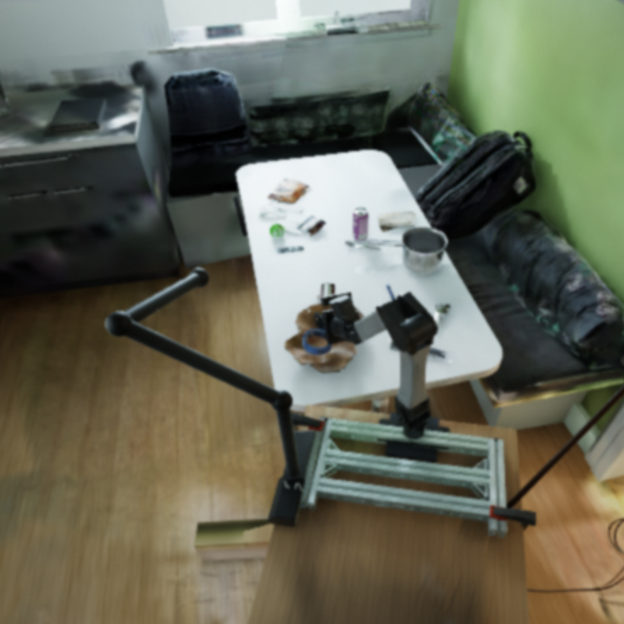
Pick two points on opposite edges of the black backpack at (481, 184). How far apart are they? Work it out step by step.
Actual size ≈ 35.4 cm
Opposite edges: (457, 154), (505, 213)
Size in pixels = √((505 − 457)² + (213 − 154)²) = 76 px
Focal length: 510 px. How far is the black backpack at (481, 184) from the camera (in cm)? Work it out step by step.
Depth = focal length × actual size ÷ size in pixels = 510 × 35.4 ÷ 76 = 237.6 cm
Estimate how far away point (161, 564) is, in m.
1.935
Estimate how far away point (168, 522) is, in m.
2.047
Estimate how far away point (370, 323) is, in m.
1.285
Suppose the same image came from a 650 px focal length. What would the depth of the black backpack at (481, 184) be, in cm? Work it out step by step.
Depth = focal length × actual size ÷ size in pixels = 650 × 35.4 ÷ 76 = 302.8 cm
